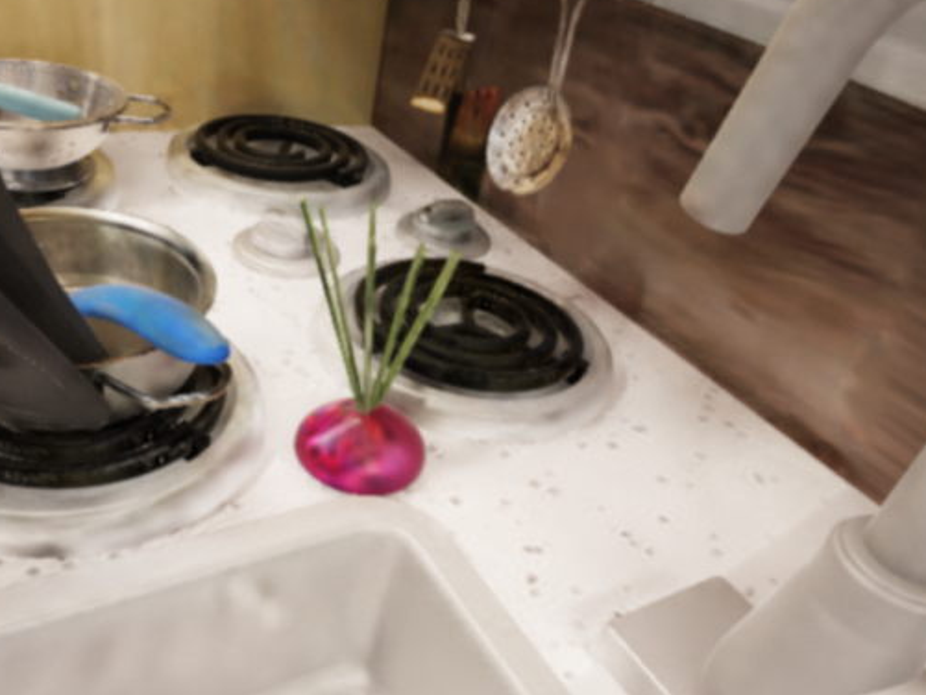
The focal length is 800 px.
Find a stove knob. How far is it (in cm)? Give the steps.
Location: (455, 222)
Opposite edges: (412, 221), (476, 221)
Apparent size = 476 - 412 = 64 px
True size ≈ 3.7 cm
Depth = focal length * true size / apparent size = 800 * 3.7 / 64 = 46.2 cm
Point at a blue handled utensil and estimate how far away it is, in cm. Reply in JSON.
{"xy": [115, 302], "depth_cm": 24.2}
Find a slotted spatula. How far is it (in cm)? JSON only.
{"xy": [451, 61], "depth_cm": 41.9}
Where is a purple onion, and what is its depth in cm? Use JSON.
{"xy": [348, 451], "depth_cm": 27.0}
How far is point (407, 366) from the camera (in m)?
0.32
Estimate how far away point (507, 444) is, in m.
0.31
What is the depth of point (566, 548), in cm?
27.0
